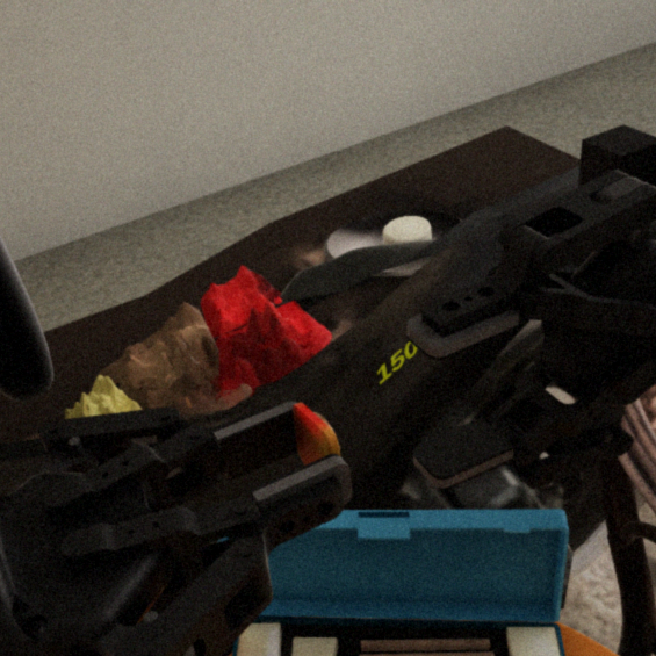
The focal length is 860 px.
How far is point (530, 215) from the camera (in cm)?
33.0
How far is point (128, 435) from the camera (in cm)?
35.1
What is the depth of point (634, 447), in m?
0.773
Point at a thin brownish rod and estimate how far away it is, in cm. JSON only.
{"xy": [461, 644], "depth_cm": 47.2}
